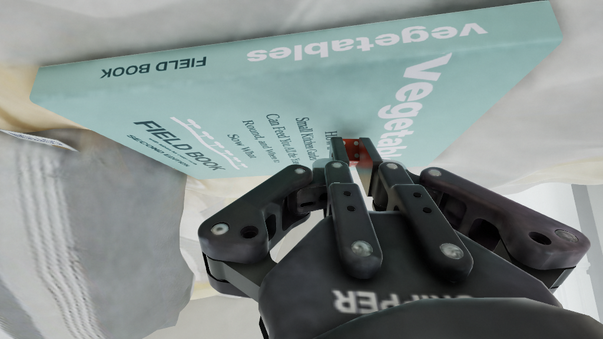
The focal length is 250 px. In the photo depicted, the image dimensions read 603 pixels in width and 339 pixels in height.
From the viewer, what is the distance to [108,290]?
10.10 inches

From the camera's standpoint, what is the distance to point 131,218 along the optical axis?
23.1 centimetres

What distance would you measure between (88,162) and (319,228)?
0.708 feet

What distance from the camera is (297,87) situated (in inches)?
4.77

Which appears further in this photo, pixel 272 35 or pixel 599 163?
pixel 599 163

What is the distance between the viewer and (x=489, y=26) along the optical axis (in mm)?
102

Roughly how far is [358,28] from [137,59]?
0.106 metres

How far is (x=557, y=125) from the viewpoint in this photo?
6.51 inches

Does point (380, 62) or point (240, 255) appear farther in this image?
point (380, 62)

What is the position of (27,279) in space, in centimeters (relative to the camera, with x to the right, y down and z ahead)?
(-23.7, 9.5, 22.0)

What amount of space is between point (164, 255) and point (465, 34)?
333mm

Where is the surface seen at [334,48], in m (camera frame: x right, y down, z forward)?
(0.014, -0.052, 0.110)

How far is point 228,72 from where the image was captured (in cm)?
11.4

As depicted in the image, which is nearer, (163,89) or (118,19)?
(118,19)

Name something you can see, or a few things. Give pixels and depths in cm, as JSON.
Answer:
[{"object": "teal book", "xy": [386, 89], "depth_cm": 12.4}]

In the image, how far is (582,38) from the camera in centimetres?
11.0

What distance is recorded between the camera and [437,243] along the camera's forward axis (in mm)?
75

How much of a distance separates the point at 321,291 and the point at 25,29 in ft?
0.509
